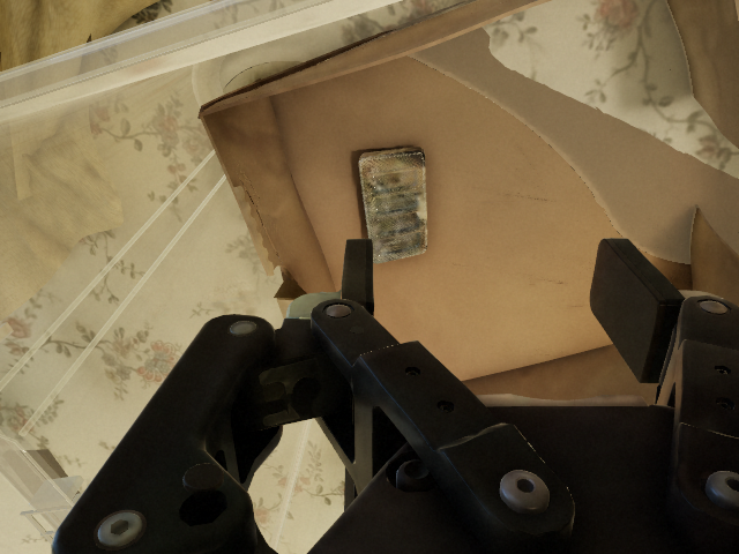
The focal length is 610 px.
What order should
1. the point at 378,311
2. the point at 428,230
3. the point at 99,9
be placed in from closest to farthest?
the point at 99,9 < the point at 428,230 < the point at 378,311

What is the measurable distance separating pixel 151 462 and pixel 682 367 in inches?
3.24

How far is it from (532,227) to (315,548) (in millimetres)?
384

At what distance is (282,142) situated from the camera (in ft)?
1.36

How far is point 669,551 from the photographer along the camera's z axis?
2.93 inches

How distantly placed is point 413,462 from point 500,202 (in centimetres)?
35.7

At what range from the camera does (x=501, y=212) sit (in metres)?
0.43

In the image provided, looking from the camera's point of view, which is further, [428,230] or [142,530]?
[428,230]

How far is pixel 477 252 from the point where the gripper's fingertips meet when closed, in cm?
27.5

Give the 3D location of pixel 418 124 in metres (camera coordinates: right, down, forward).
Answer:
(0.032, -0.101, 0.404)

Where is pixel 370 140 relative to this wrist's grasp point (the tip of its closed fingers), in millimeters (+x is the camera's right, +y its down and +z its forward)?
(-30, -88, 237)

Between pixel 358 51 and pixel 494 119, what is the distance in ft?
0.33

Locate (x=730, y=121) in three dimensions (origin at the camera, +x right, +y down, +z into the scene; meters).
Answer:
(0.187, -0.080, 0.318)

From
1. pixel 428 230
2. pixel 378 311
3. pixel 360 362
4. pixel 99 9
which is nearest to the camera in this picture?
pixel 360 362

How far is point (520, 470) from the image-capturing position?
0.252ft

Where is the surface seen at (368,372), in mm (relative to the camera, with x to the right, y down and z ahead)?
(0, 15, 98)

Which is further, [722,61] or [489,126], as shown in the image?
[489,126]

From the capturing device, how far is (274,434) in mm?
123

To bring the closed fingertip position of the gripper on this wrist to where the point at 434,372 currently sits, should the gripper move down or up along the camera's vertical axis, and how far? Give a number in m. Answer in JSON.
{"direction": "down", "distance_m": 0.018}

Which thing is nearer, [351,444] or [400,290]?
[351,444]

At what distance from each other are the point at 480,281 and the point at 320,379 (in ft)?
1.14

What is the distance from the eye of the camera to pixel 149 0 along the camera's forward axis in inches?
14.47

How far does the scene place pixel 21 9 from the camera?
297 millimetres

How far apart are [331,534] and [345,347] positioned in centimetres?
3.8

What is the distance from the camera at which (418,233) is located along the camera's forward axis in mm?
426

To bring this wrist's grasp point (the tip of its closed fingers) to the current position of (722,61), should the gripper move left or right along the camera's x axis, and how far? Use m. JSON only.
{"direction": "right", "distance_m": 0.146}

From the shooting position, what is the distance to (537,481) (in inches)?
2.95
